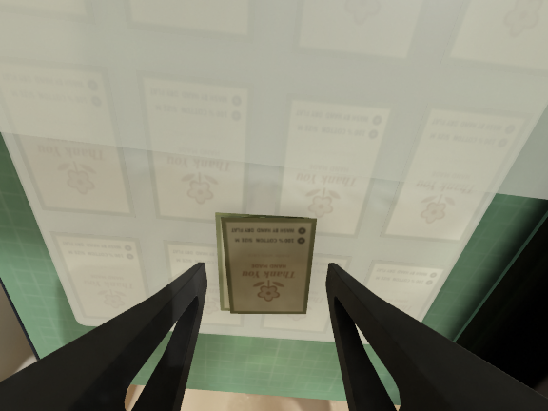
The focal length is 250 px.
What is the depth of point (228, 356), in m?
0.177
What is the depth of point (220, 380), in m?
0.191
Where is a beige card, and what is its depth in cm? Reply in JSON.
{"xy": [256, 245], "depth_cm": 12.0}
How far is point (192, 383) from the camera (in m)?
0.194
